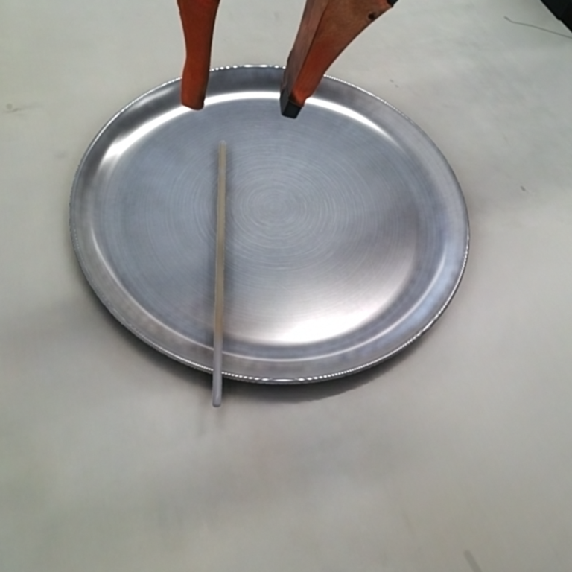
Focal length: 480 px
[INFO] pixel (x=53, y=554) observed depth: 22.1cm
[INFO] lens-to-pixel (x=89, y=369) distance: 26.5cm
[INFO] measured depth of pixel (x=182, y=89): 20.2cm
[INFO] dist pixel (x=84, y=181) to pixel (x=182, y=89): 14.0cm
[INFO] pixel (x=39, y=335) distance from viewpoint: 27.1cm
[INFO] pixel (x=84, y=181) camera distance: 31.1cm
